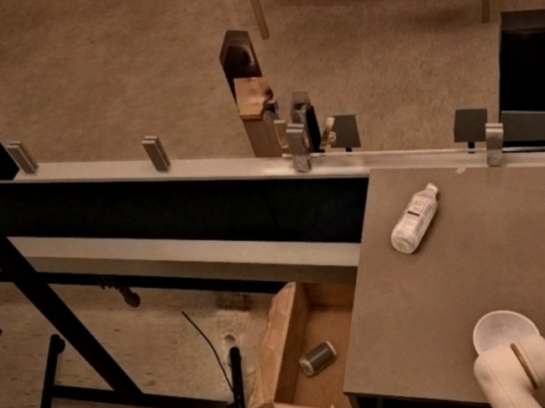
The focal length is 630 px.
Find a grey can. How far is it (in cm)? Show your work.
Location: (317, 359)
Opposite edges: (303, 368), (333, 346)
Size in the image = √((333 - 303)² + (368 - 346)²) = 37 px
True size ≈ 12.6 cm
Depth = focal length × true size / size in the image = 630 × 12.6 / 37 = 214.5 cm
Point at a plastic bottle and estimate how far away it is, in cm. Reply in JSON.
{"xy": [413, 232], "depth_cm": 152.4}
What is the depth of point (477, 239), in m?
1.534
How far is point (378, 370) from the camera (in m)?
1.358
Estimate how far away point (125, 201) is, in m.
2.174
